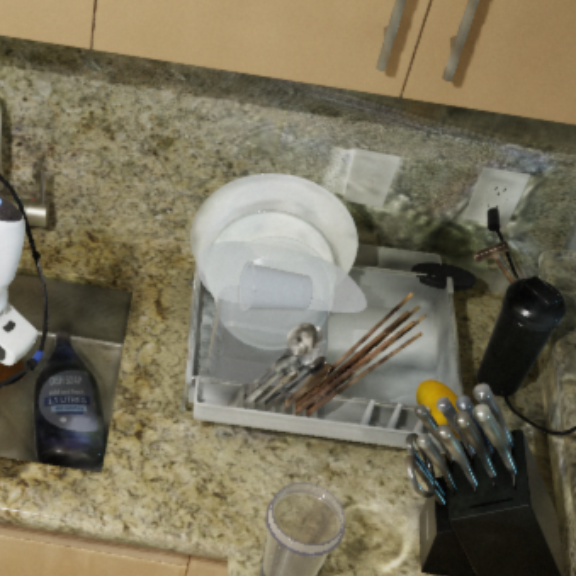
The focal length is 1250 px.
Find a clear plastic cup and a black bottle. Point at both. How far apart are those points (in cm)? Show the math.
Clear plastic cup: at (301, 517), depth ~ 171.6 cm
Black bottle: at (546, 304), depth ~ 186.3 cm
Offset across the image ~ 48.2 cm
Depth offset = 186.3 - 171.6 = 14.7 cm
Total distance = sqrt(offset across the image**2 + depth offset**2) = sqrt(48.2**2 + 14.7**2) = 50.4 cm
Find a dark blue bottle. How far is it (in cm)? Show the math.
Pixel: (62, 383)
Edges: (34, 401), (101, 397)
Apparent span = sqrt((101 - 34)**2 + (401 - 397)**2) = 67 px
Physical span ~ 11.2 cm
Depth = focal length * physical span / apparent span = 1250 * 11.2 / 67 = 209.0 cm
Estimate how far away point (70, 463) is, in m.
2.00
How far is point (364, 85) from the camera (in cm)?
156.1
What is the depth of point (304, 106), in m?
1.96
